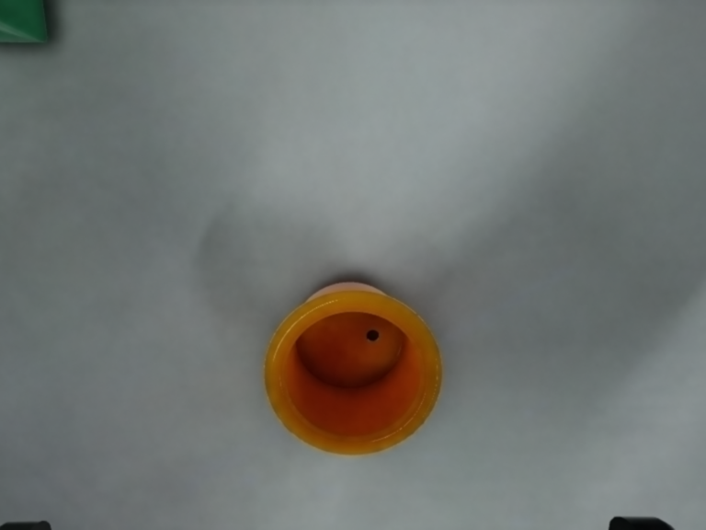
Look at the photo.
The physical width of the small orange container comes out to 2.0 inches.
